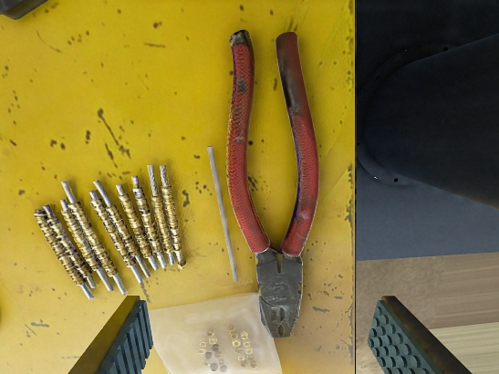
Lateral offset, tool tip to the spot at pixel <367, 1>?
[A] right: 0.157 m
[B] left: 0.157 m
A
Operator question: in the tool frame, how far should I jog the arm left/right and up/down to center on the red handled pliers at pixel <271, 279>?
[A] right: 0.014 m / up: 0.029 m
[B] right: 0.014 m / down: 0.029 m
B
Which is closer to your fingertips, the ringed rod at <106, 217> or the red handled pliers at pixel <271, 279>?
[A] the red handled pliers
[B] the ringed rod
A
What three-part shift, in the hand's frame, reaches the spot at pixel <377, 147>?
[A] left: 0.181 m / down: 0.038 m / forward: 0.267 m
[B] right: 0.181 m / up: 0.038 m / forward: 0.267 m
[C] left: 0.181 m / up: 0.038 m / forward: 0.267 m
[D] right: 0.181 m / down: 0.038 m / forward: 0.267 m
B
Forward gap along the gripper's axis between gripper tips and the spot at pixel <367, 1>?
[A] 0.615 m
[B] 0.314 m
B
